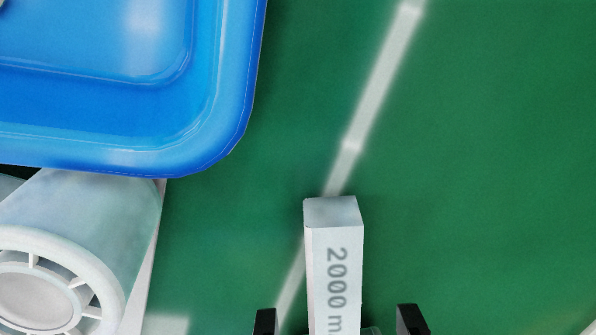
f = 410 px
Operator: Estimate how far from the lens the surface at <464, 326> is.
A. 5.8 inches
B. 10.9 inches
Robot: B.
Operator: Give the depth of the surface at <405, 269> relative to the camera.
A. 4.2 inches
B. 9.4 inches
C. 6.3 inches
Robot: B.
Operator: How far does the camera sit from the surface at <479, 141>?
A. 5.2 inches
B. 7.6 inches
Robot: B.
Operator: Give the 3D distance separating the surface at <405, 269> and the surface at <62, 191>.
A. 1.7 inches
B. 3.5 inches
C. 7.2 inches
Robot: C.
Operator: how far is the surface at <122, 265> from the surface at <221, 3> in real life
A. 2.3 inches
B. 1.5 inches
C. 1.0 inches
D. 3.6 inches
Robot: D.
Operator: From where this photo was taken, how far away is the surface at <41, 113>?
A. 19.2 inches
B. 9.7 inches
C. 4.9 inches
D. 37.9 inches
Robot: C.
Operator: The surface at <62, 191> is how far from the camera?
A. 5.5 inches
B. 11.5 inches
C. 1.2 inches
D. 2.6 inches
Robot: A.
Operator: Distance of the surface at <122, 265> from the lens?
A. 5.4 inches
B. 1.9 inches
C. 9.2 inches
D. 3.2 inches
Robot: A.
